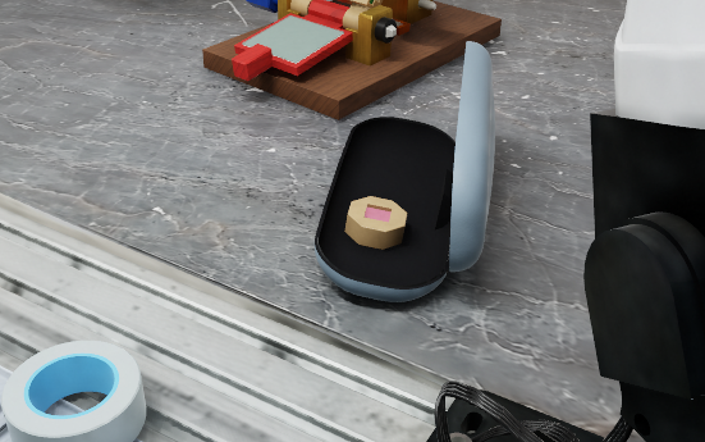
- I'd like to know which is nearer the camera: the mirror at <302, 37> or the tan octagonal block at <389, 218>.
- the tan octagonal block
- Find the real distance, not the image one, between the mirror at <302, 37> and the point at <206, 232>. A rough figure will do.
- 20 centimetres
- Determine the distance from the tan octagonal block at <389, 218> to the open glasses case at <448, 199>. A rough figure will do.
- 3 centimetres
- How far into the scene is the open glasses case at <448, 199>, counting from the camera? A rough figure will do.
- 44 centimetres
